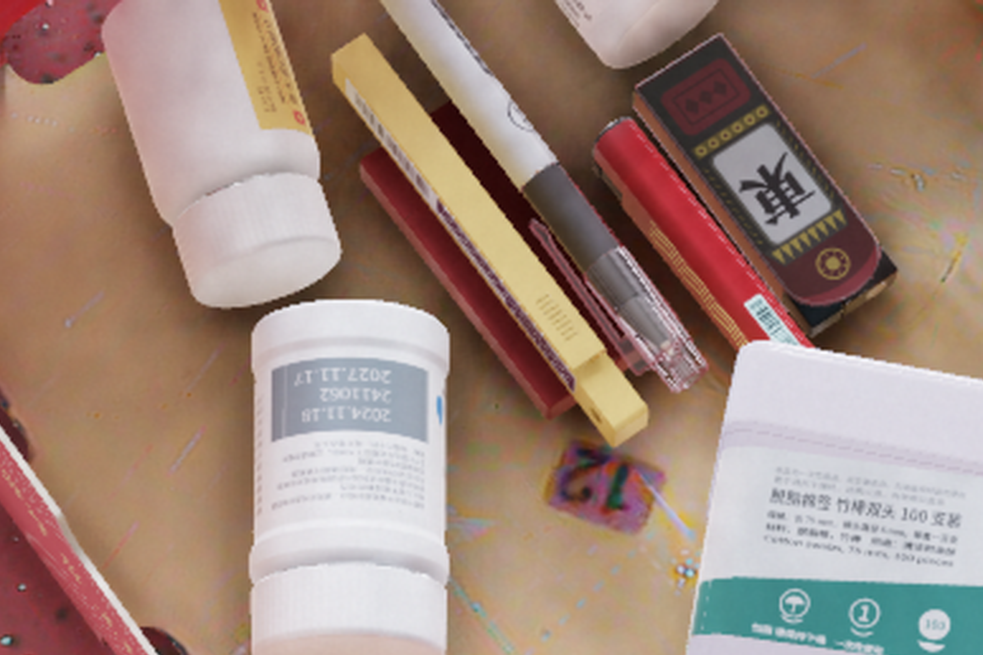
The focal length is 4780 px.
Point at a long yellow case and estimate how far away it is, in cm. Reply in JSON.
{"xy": [389, 112], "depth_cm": 100.6}
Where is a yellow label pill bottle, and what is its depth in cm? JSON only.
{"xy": [232, 97], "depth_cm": 99.4}
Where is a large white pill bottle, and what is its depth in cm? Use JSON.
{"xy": [359, 448], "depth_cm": 96.9}
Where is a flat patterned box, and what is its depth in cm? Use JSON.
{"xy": [814, 229], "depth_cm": 101.9}
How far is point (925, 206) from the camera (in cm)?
103.3
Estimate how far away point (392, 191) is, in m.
1.02
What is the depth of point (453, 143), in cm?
102.1
